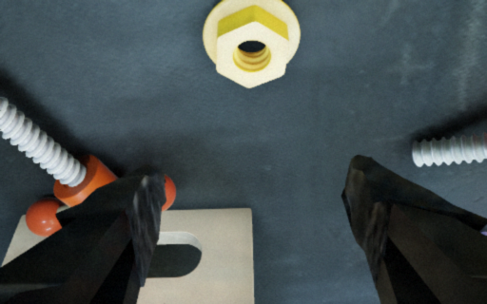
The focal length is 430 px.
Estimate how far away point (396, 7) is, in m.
0.145
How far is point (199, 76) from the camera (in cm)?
16.7
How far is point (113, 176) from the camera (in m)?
0.199
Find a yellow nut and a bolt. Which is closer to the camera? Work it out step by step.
Yellow nut: pixel (273, 17), depth ≈ 14.3 cm
Bolt: pixel (468, 151), depth ≈ 17.6 cm
Depths: 14.3 < 17.6
Closer: yellow nut
